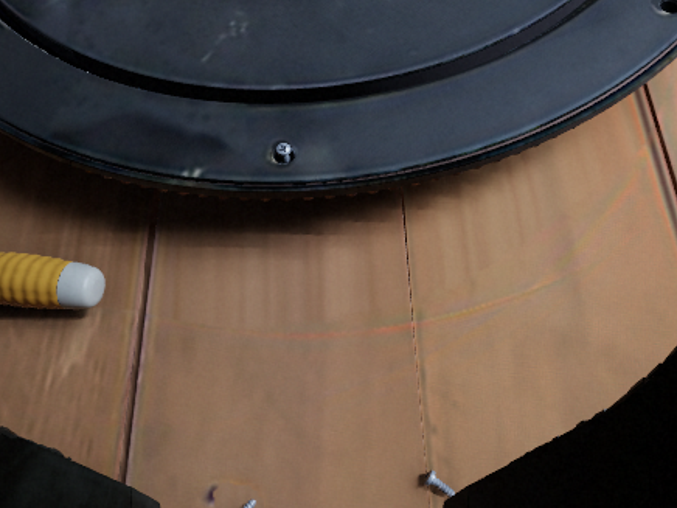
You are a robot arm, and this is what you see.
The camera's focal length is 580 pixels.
- How much should the hand move in the plane normal to the approach direction to point right at the yellow screwdriver located at [20, 281]? (Unit: centimetres)
- 9.4 cm to the left and 1.0 cm up
- What's the left-right and up-down distance between where the gripper is pointing and the surface at [320, 78]? (Unit: centimetres)
- 0.4 cm to the right and 7.7 cm up
- Tell me the along-axis distance from the gripper's tips to the yellow screwdriver located at [20, 281]. (Unit: centimetres)
- ~9.4 cm
- How far does the surface at [320, 78] lie from the point of view of this shot? (Unit: centimetres)
- ~19.3 cm
